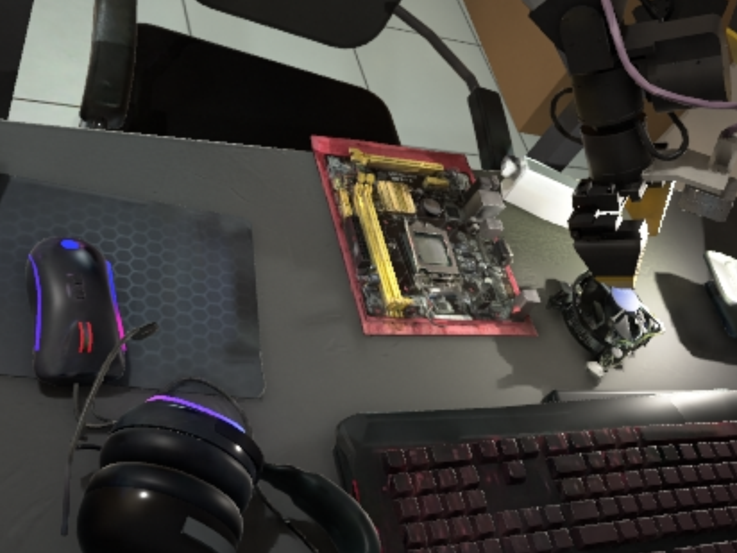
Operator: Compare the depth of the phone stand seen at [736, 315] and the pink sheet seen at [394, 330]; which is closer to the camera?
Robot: pink sheet
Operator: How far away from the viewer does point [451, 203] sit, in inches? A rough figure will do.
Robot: 36
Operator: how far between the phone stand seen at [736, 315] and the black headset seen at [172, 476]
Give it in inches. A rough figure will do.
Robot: 29
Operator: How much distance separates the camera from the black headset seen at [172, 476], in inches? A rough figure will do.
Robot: 21
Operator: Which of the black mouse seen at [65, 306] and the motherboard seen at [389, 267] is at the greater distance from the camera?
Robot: motherboard
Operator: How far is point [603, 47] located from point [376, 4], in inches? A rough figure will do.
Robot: 31
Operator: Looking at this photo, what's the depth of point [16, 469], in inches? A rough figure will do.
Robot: 23
